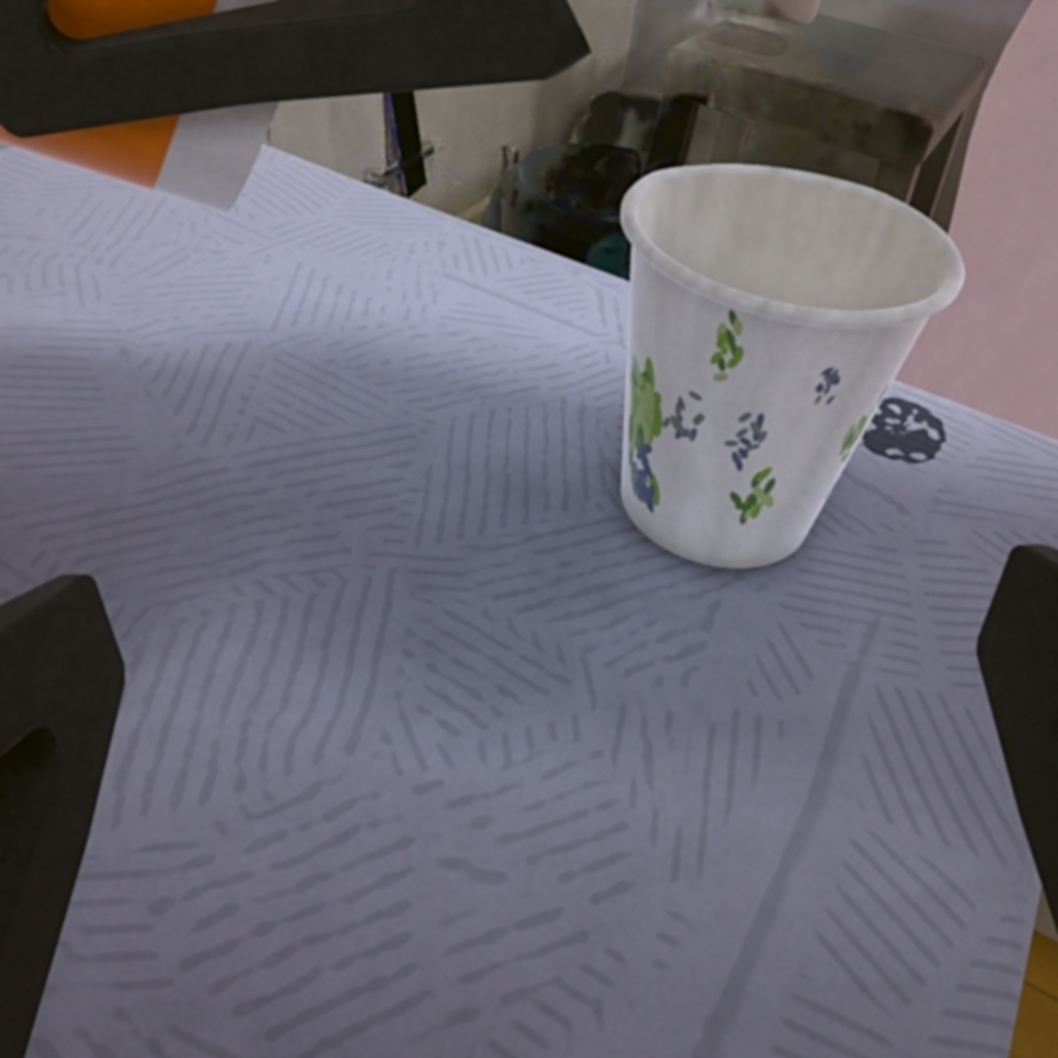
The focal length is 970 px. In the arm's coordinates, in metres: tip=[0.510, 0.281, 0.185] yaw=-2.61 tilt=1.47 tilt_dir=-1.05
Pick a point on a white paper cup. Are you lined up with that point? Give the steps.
White paper cup: at (807, 329)
Going straight down, the gripper lands at: (478, 1000)
Error right in the image ≈ 0.056 m
Error up in the image ≈ 0.103 m
Image right, in the arm's axes = (cos(yaw), sin(yaw)) = (cos(-2.61), sin(-2.61)) = (-0.862, -0.507)
Image up, in the arm's axes = (-sin(yaw), cos(yaw)) = (0.507, -0.862)
Move = error right · image right + error up · image up = 0.056 · (-0.862, -0.507) + 0.103 · (0.507, -0.862) = (0.004, -0.117) m
New position = tip + move = (0.510, 0.281) + (0.004, -0.117) = (0.514, 0.164) m
Length of the move = √(0.004² + (-0.117)²) = 0.117 m
Lined up (within 0.02 m)? 0.117 ≥ 0.02, so no
